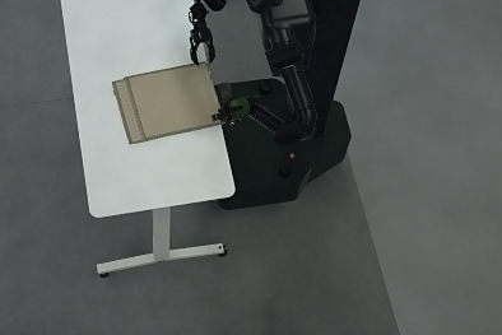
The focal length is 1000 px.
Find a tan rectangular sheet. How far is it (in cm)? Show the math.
Location: (170, 101)
Endpoints: (119, 112), (215, 91)
Apparent size = √((215 − 119)² + (112 − 91)²) = 98 px
Physical size ≈ 42.3 cm
Depth = focal length × physical size / apparent size = 1000 × 42.3 / 98 = 431.6 cm
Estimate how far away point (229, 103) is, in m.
4.023
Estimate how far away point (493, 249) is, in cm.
506.8
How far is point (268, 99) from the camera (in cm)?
499.4
